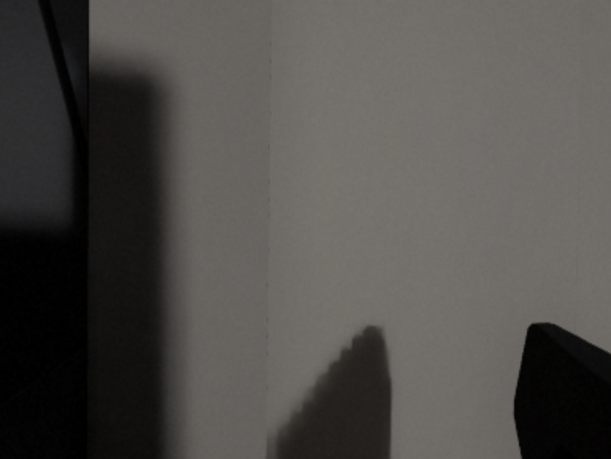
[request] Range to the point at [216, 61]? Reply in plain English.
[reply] It's 7cm away.
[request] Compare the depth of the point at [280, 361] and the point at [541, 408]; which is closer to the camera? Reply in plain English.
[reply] The point at [541, 408] is nearer the lens.
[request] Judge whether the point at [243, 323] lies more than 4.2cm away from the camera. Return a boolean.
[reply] True
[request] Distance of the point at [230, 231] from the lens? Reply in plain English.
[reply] It's 7cm away.
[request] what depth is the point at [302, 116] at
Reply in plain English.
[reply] Roughly 14cm.
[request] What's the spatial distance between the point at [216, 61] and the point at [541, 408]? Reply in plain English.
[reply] Roughly 5cm.
